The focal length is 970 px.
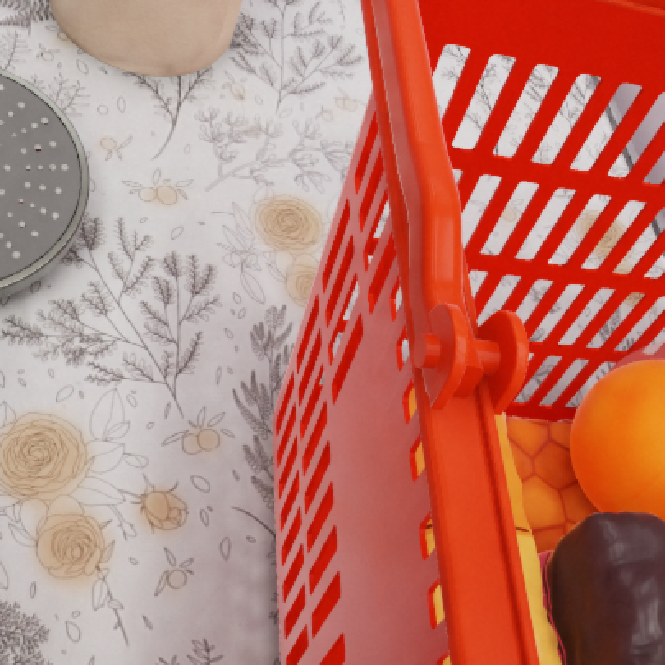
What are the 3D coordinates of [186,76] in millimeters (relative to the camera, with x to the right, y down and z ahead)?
(-84, -147, 556)

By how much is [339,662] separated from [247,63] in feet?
1.144

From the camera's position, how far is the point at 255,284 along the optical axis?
1.617ft

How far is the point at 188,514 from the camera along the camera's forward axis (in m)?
0.419

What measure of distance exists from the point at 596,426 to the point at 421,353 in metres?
0.235

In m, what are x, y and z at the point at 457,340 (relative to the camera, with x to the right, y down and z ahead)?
(0.023, 0.002, 0.183)

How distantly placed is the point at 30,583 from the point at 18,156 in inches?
7.48

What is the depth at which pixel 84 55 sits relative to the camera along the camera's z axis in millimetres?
541

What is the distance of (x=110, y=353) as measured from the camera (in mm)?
448

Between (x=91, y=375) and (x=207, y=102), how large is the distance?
0.623ft

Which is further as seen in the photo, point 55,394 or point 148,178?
point 148,178

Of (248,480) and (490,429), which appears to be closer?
(490,429)

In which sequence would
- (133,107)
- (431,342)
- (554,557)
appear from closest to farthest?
(431,342) < (554,557) < (133,107)

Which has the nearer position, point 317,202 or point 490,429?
point 490,429

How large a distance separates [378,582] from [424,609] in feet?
0.125

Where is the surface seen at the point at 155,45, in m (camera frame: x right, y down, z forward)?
(-0.096, -0.156, 0.527)

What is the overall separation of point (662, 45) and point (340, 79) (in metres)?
0.312

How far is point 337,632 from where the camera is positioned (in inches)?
11.84

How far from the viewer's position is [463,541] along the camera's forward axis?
0.179 metres

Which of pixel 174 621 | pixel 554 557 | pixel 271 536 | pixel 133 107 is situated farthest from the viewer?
pixel 133 107

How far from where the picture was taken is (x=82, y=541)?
0.400 meters

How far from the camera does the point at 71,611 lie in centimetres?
38.4

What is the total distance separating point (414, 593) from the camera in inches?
9.11
